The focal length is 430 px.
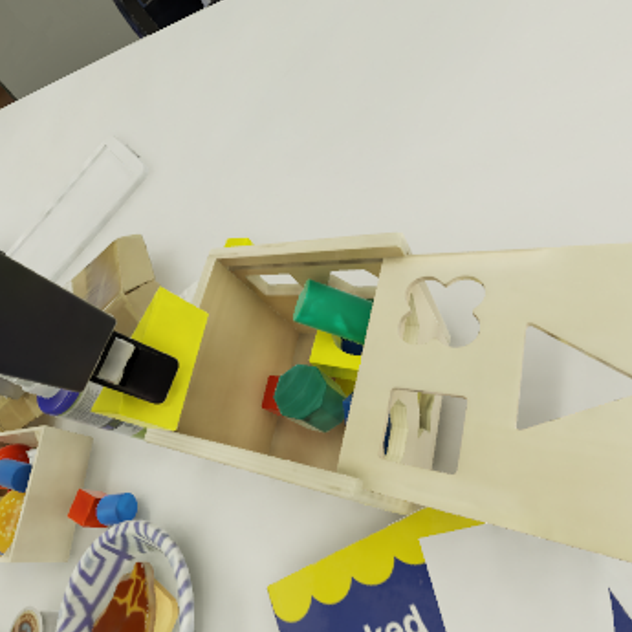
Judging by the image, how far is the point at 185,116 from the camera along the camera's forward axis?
70.3 centimetres

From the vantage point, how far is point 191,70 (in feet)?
2.508

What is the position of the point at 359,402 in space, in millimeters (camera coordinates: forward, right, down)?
(217, 20, 45)

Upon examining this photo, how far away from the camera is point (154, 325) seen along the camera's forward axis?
18.6 centimetres

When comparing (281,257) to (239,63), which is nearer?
(281,257)

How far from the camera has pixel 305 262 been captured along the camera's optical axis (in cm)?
27.8

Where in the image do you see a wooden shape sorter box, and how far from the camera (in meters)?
[537, 479], 0.172 meters

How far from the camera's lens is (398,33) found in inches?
21.58

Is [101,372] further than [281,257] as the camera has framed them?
No

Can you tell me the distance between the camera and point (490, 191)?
0.396 metres

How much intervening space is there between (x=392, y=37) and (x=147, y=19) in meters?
1.358

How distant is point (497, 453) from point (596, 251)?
0.099 m

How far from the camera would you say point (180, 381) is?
0.193 m

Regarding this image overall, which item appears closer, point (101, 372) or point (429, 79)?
point (101, 372)

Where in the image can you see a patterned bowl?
(99, 576)

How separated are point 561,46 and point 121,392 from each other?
19.11 inches

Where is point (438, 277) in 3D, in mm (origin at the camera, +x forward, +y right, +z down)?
(230, 60, -18)

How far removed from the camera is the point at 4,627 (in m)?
0.406

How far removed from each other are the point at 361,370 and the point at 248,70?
24.31 inches
